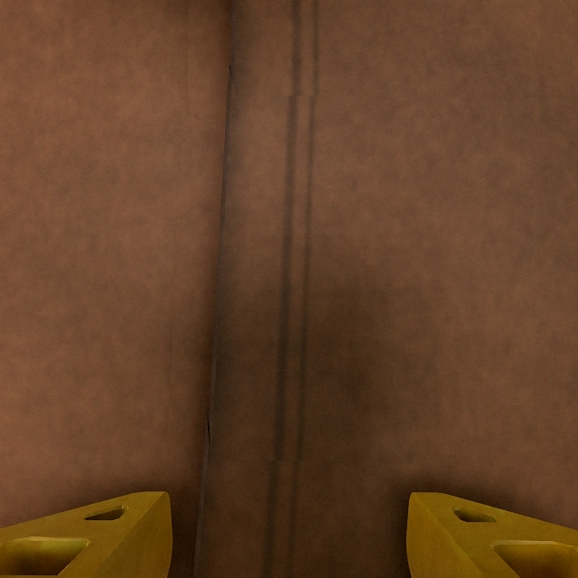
(1) i need the depth for point (75, 12)
Solution: 4.5 inches
(2) For this image, determine the depth of point (113, 567).
Solution: 2.5 inches
(3) Compute the depth of point (482, 135) in camera coordinates.
Solution: 4.3 inches
(4) How much distance separates the camera from point (396, 458)?
Solution: 3.9 inches
(5) how far apart point (396, 458) and point (482, 135)
Solution: 2.8 inches
